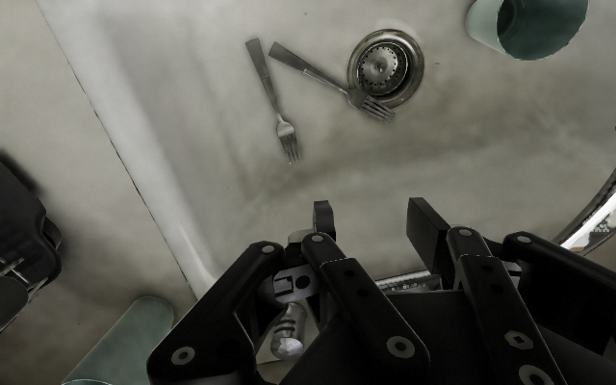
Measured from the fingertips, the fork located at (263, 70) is 372 mm away.
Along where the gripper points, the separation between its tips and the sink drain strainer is 378 mm.
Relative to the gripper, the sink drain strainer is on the right.
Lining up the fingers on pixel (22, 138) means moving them 325 mm to the left and 1 mm up.
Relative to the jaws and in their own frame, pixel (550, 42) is 244 mm to the right, 96 mm up and 238 mm forward.
